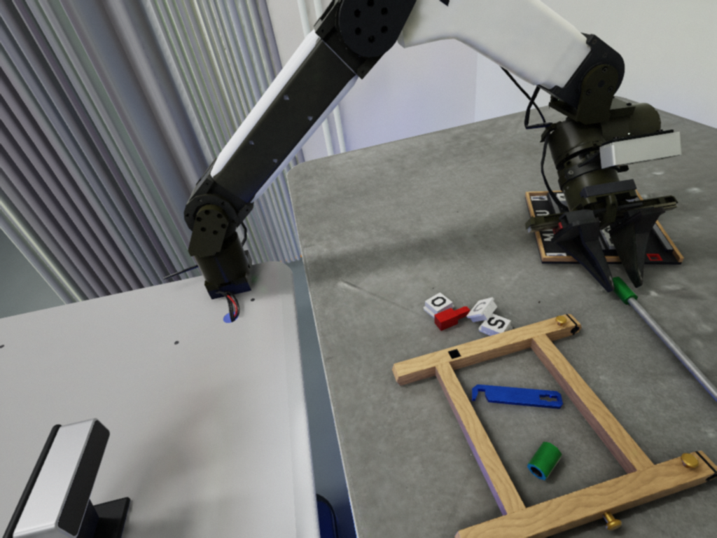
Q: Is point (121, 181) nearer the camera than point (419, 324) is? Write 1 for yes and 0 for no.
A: 0
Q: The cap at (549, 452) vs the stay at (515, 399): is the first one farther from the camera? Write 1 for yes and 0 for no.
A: 0
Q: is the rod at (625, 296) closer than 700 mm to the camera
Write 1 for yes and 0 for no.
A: 1
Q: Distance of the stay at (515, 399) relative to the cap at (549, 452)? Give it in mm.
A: My estimate is 56 mm.
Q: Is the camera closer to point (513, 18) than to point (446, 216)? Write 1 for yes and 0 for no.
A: 1
